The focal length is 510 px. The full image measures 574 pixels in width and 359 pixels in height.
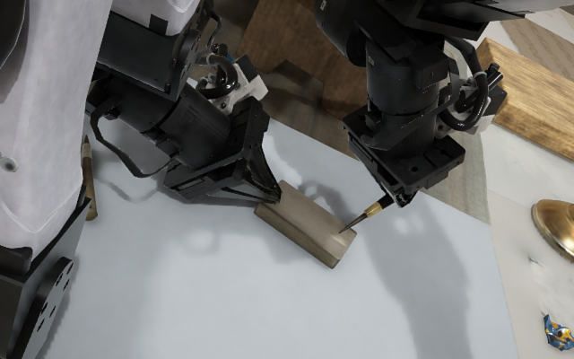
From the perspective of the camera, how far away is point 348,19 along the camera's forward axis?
1.332ft

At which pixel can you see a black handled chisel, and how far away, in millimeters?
[376, 208], 523 millimeters

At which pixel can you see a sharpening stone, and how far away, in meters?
(322, 245), 0.498 meters

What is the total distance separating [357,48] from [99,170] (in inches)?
10.14

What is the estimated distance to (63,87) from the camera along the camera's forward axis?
0.17 meters

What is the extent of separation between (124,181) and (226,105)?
121 millimetres

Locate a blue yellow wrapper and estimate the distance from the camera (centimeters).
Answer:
(560, 338), 56.9 centimeters

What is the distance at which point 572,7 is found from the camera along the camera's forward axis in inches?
79.34

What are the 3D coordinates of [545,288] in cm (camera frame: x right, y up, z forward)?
(32.1, -13.5, 63.2)

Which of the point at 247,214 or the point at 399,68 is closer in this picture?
the point at 399,68

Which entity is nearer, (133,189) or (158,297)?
(158,297)

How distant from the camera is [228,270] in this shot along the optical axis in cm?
45.2

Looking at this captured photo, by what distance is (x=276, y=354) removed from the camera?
0.41 m

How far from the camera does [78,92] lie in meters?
0.19

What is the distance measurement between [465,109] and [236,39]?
0.41 metres

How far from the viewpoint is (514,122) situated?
91.6 centimetres

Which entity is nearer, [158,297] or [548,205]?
[158,297]

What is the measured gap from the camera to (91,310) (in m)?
0.38

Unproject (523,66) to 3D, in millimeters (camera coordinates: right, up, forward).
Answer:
(500, 238, 1080)

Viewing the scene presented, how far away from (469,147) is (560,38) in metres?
1.08
